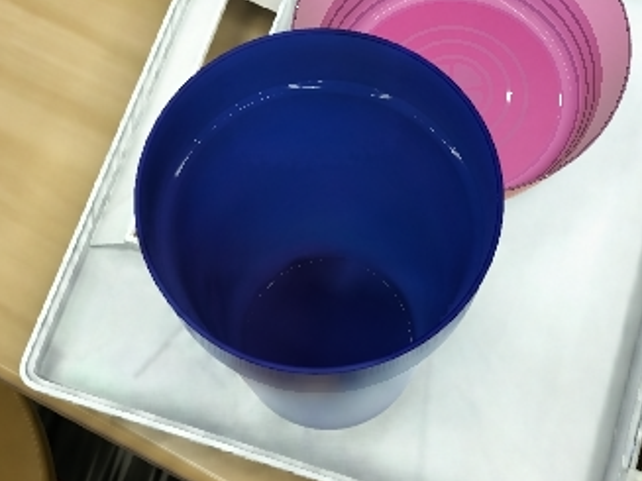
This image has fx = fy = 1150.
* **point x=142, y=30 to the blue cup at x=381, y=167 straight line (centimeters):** 16.3
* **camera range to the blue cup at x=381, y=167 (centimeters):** 34.3
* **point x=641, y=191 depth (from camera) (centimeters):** 42.9
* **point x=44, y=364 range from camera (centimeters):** 40.0
